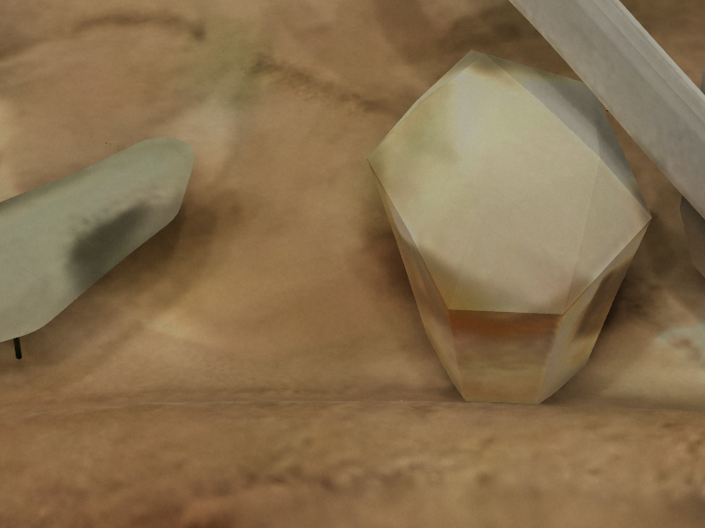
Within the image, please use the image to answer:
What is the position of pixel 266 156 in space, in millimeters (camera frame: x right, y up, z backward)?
(-15, 19, -535)

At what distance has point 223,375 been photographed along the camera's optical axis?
1.614 feet

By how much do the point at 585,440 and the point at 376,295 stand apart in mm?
68

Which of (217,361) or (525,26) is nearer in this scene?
(217,361)

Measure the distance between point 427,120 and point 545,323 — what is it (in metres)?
0.040

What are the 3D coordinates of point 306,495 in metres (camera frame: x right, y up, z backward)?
(-0.007, -0.034, -0.449)

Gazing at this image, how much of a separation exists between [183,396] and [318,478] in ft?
0.141

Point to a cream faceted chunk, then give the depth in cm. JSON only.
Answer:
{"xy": [525, 267], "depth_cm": 45.9}

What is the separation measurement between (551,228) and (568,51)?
2.7 cm

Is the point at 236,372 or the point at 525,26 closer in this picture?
the point at 236,372

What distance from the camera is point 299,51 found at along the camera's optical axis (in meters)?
0.557

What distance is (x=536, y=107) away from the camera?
47.3 centimetres

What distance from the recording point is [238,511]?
17.67 inches

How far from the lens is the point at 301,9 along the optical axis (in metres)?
0.567

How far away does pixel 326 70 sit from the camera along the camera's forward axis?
1.814 ft

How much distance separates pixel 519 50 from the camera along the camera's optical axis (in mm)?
556

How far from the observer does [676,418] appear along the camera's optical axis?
17.84 inches

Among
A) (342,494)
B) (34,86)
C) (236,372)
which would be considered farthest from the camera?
(34,86)
